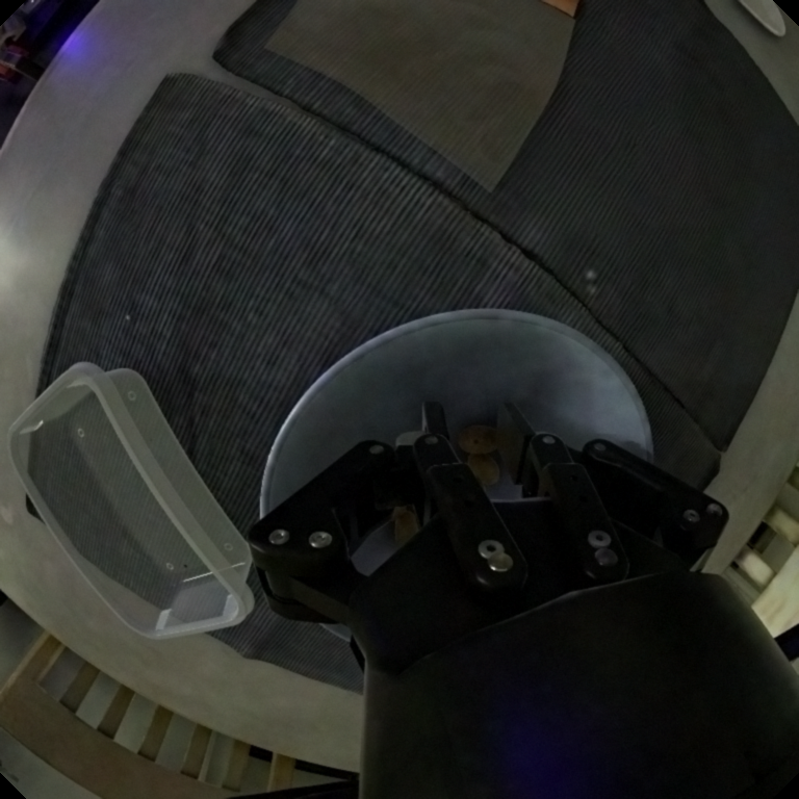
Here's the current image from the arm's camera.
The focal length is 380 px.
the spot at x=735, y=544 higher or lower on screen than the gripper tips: lower
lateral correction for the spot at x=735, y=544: right
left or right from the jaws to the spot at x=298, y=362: left
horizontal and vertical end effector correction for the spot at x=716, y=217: 17.8 cm to the right, then 12.2 cm up
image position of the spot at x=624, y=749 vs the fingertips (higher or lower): lower
